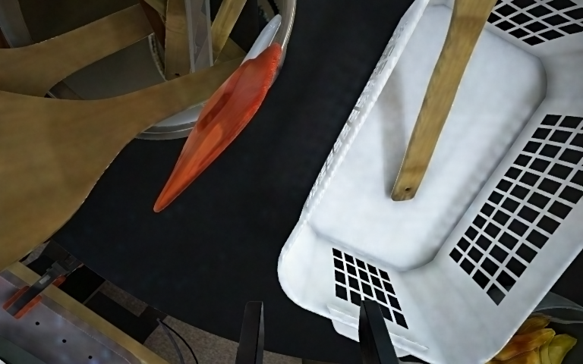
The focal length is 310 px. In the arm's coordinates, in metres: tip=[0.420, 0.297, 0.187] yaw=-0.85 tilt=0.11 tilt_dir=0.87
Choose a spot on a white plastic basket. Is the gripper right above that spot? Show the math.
White plastic basket: at (354, 187)
Spot straight below the gripper: (305, 223)
Offset right in the picture ≈ 0.055 m
Offset up in the picture ≈ -0.006 m, after correcting for the viewing angle (in raw pixels, the point is above the landing spot)
Picture right, in the arm's axes = (cos(yaw), sin(yaw)) = (cos(-0.85), sin(-0.85)) = (0.660, -0.751)
Picture up, in the arm's axes = (-sin(yaw), cos(yaw)) = (0.751, 0.660)
Move = offset right × picture right + offset up × picture up = 0.055 × (0.660, -0.751) + (-0.006) × (0.751, 0.660) = (0.032, -0.045) m
Goal = tip + move = (0.420, 0.297) + (0.032, -0.045) = (0.452, 0.252) m
Distance to move = √(0.032² + (-0.045)²) = 0.055 m
Lined up (within 0.02 m)? 0.055 ≥ 0.02, so no
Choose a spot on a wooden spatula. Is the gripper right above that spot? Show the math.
Wooden spatula: at (440, 105)
Spot straight below the gripper: (305, 223)
Offset right in the picture ≈ 0.106 m
Offset up in the picture ≈ 0.083 m
Picture right, in the arm's axes = (cos(yaw), sin(yaw)) = (cos(-0.85), sin(-0.85)) = (0.660, -0.751)
Picture up, in the arm's axes = (-sin(yaw), cos(yaw)) = (0.751, 0.660)
Move = offset right × picture right + offset up × picture up = 0.106 × (0.660, -0.751) + 0.083 × (0.751, 0.660) = (0.132, -0.025) m
Goal = tip + move = (0.420, 0.297) + (0.132, -0.025) = (0.552, 0.272) m
Distance to move = √(0.132² + (-0.025)²) = 0.134 m
Lined up (within 0.02 m)? 0.134 ≥ 0.02, so no
